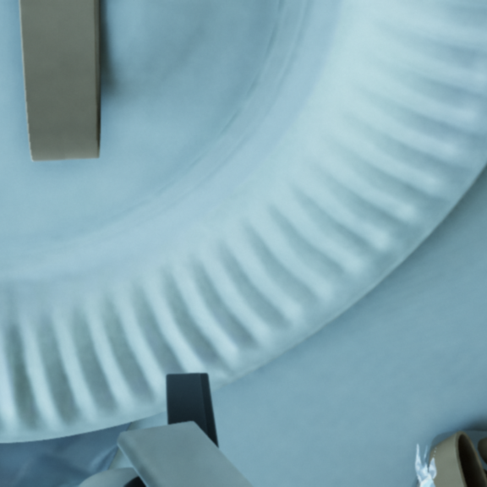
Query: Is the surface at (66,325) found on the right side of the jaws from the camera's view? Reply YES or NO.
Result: NO
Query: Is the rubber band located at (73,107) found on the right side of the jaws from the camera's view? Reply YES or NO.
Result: NO
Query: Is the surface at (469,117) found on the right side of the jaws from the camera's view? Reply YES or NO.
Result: YES
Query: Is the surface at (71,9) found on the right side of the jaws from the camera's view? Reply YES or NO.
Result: NO
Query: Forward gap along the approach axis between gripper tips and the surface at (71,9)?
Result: 0.8 in
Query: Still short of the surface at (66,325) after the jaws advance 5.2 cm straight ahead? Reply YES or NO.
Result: YES
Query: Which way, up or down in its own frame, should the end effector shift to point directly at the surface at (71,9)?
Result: up
